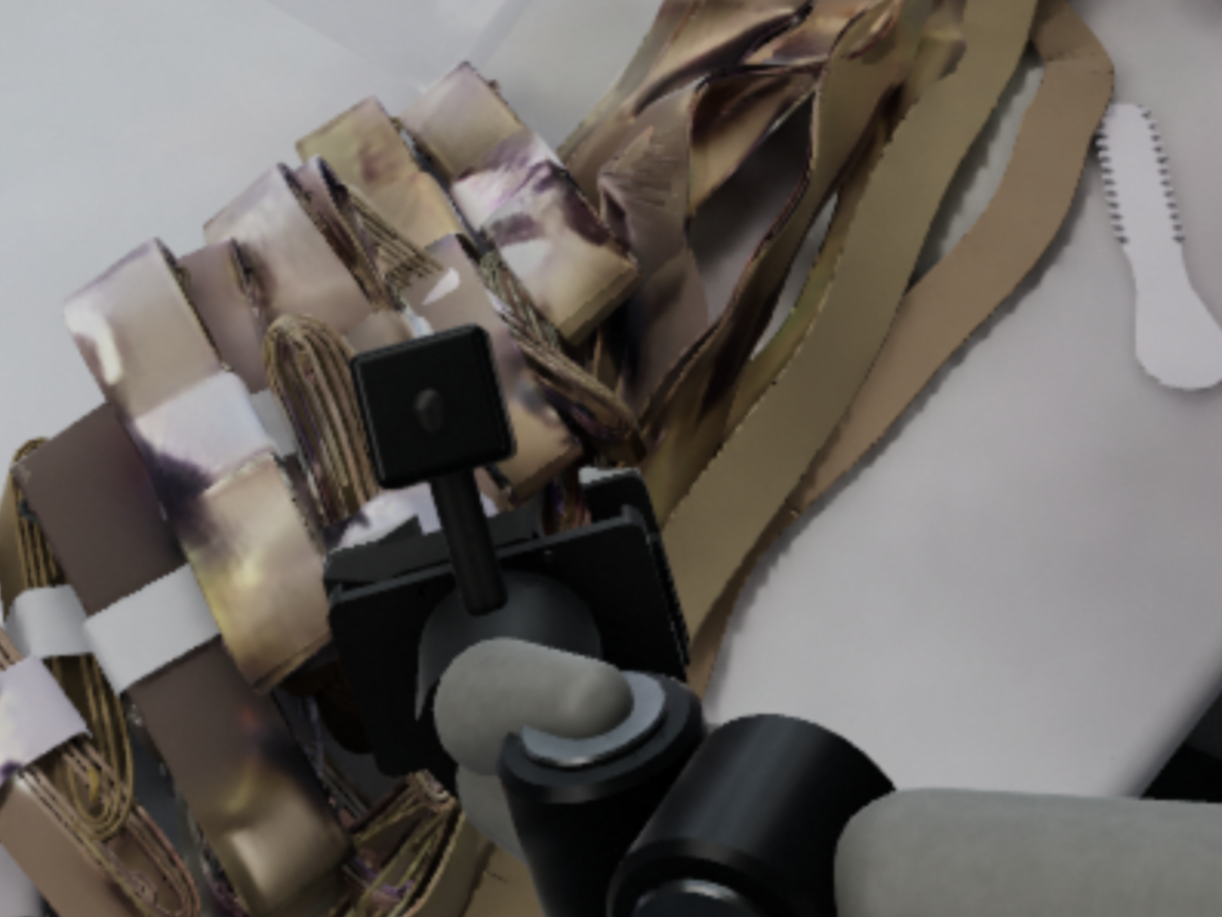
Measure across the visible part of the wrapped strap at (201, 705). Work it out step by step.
True span: about 19.8 cm
Opposite edges: (48, 440), (307, 889)
Span in the image = sqrt((307 - 48)^2 + (889 - 440)^2) = 518 px
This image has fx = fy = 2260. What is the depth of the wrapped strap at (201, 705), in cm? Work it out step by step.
Depth = focal length * true span / span in the image = 2260 * 19.8 / 518 = 86.4 cm
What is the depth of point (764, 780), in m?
0.560
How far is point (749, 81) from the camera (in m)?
1.137
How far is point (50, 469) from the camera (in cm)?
87.0
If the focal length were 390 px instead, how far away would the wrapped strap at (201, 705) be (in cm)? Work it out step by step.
Depth = focal length * true span / span in the image = 390 * 19.8 / 518 = 14.9 cm
